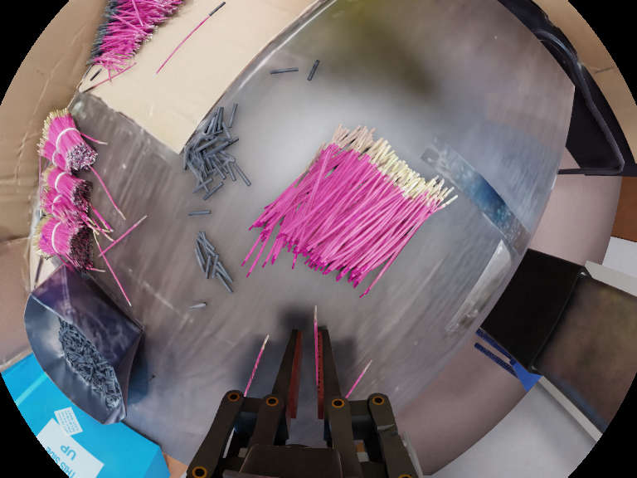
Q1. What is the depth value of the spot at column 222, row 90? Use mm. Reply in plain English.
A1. The distance between the lens and the spot at column 222, row 90 is 149 millimetres.

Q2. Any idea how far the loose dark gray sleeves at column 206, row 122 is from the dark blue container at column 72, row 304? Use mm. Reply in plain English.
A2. The distance separating the loose dark gray sleeves at column 206, row 122 and the dark blue container at column 72, row 304 is roughly 208 millimetres.

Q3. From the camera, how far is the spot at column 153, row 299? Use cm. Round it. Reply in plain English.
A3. The spot at column 153, row 299 is at a depth of 18 centimetres.

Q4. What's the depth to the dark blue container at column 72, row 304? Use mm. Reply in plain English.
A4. Measured from the camera, the dark blue container at column 72, row 304 is 129 millimetres away.

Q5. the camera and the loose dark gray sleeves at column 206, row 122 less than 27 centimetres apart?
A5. Yes.

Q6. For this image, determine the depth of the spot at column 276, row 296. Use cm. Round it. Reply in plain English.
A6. The distance from the camera to the spot at column 276, row 296 is 18 centimetres.

